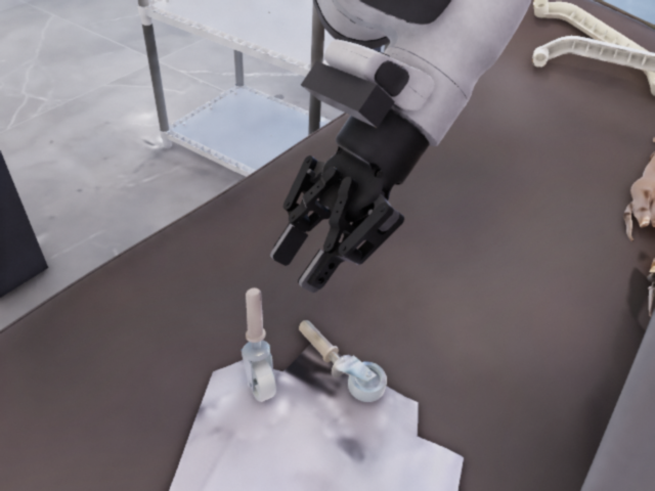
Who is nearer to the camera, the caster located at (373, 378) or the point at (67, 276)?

caster located at (373, 378)

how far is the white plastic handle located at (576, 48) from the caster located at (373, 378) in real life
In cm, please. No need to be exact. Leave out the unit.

83

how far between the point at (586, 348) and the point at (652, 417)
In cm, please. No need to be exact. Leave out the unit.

28

